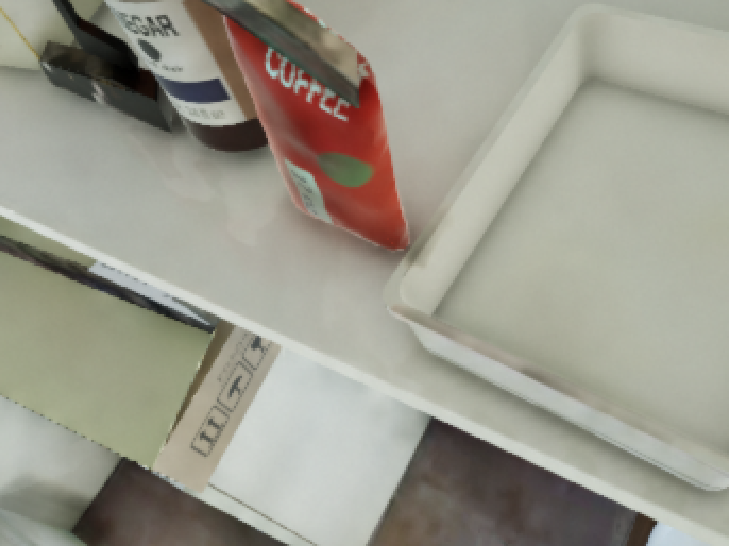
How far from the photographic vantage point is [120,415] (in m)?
0.689

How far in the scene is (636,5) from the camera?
39.2 cm

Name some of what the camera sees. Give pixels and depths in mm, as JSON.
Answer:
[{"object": "white tray", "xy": [657, 183], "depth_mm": 322}, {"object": "red coffee bag", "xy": [302, 92], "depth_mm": 252}]

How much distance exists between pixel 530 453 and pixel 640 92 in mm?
199

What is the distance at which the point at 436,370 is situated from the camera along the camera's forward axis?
0.998 feet

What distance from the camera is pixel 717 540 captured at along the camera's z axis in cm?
25.1

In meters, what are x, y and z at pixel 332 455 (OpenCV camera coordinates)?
(-0.052, 0.299, 1.122)

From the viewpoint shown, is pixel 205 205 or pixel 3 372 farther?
pixel 3 372

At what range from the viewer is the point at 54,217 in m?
0.411

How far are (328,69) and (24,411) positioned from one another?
4.474 ft

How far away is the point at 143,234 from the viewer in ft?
1.272

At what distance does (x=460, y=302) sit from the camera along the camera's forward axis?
0.313 meters

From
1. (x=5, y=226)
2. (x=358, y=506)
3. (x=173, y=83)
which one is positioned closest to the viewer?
(x=173, y=83)

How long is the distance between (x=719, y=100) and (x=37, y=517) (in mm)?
1588

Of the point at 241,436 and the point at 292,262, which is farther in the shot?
the point at 241,436

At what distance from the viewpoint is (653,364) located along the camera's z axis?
27.8 centimetres

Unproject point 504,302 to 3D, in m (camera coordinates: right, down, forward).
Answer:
(0.064, 0.014, 0.308)

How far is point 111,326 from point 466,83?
0.498m
